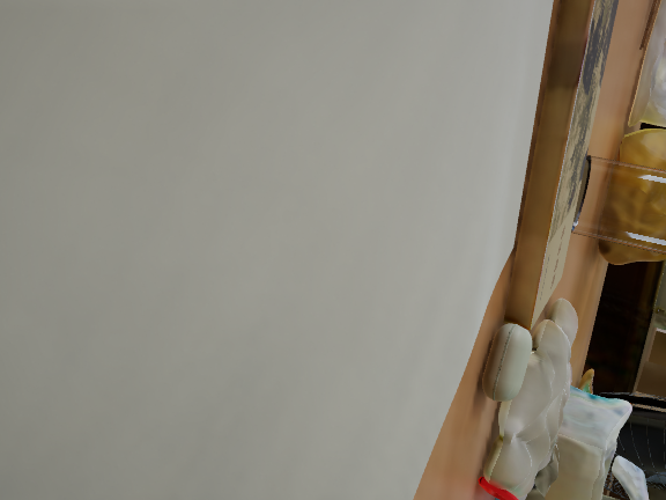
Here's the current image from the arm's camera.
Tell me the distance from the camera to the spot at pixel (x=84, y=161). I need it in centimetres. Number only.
7
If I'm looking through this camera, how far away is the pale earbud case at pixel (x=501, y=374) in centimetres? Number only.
52
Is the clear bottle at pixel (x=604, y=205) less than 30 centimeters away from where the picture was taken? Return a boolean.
False
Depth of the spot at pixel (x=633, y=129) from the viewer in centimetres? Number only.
102
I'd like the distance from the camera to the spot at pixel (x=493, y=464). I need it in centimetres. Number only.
62
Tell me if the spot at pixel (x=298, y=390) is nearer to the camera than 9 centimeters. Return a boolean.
False
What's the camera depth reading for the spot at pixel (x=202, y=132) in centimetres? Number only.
8
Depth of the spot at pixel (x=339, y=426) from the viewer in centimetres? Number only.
16
